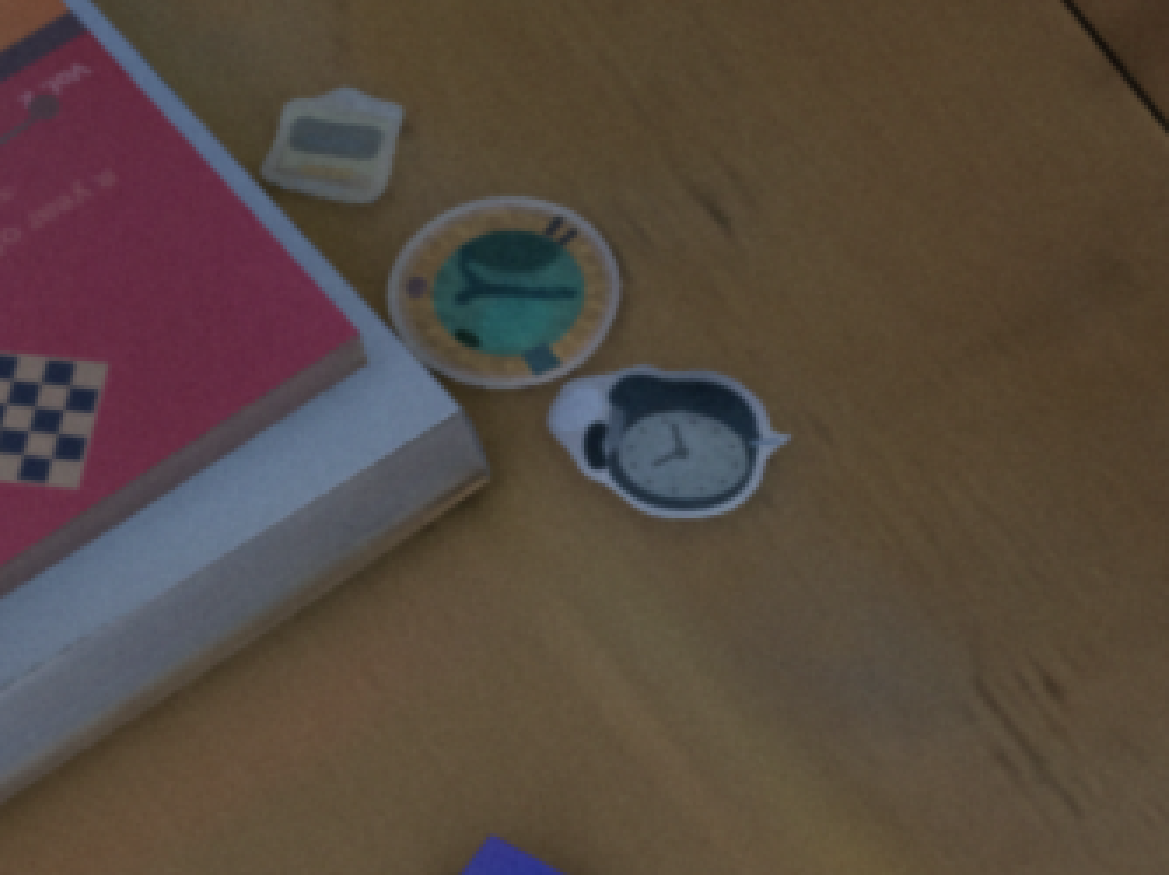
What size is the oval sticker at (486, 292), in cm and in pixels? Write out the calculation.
Physical size ≈ 6.2 cm
Endpoints: (389, 292), (619, 292)
Apparent size = 619 - 389 = 230 px
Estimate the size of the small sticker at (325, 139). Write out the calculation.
Physical size ≈ 3.2 cm
Endpoints: (280, 128), (391, 156)
Apparent size = √((391 - 280)² + (156 - 128)²) = 114 px
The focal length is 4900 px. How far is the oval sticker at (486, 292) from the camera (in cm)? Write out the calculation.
Depth = focal length × physical size / apparent size = 4900 × 6.2 / 230 = 132.1 cm
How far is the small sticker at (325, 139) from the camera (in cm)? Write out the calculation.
Depth = focal length × physical size / apparent size = 4900 × 3.2 / 114 = 137.5 cm
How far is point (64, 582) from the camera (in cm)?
123.5
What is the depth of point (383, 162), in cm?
134.1
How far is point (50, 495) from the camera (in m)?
1.227
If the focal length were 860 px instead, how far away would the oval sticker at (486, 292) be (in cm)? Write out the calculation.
Depth = focal length × physical size / apparent size = 860 × 6.2 / 230 = 23.2 cm
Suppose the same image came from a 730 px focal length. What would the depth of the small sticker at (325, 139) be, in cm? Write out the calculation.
Depth = focal length × physical size / apparent size = 730 × 3.2 / 114 = 20.5 cm
